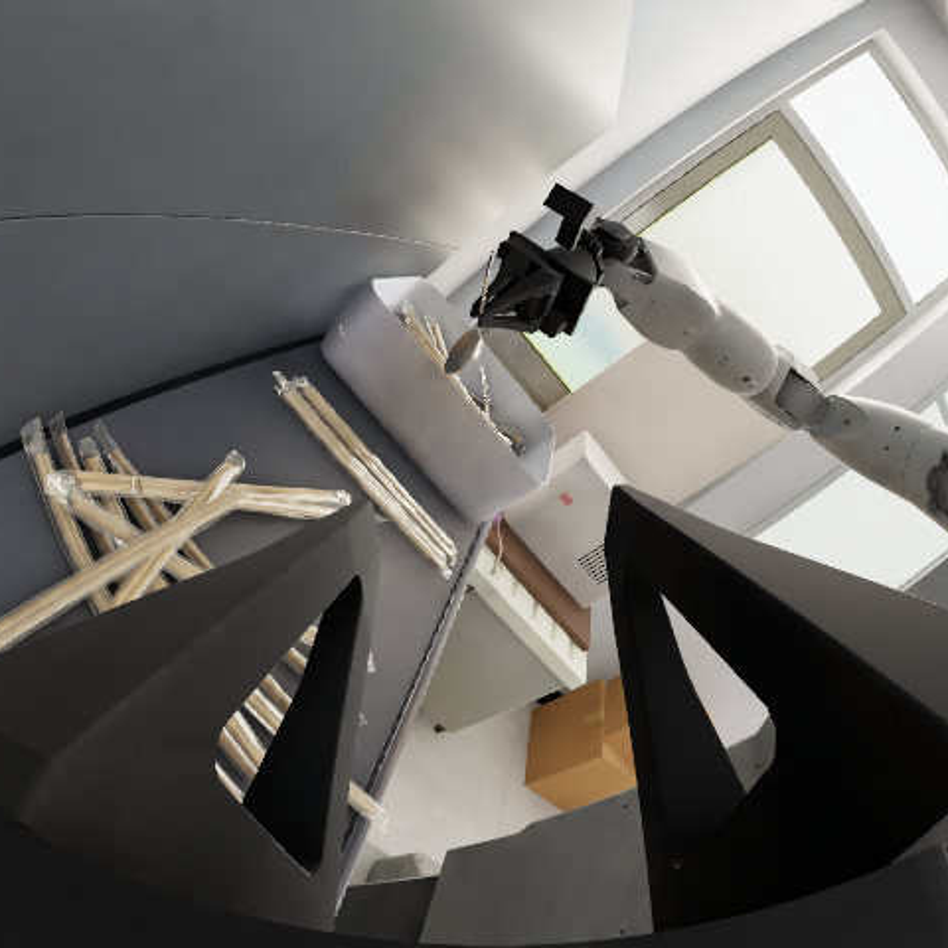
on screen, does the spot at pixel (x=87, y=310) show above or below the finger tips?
Above.
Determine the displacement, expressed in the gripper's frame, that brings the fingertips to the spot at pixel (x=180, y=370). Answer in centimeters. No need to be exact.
Left 25 cm, down 6 cm, forward 28 cm.
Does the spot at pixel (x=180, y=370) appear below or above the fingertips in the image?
Above.
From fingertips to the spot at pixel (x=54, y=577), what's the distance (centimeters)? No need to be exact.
26 cm.
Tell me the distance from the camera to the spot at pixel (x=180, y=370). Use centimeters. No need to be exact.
36 cm.
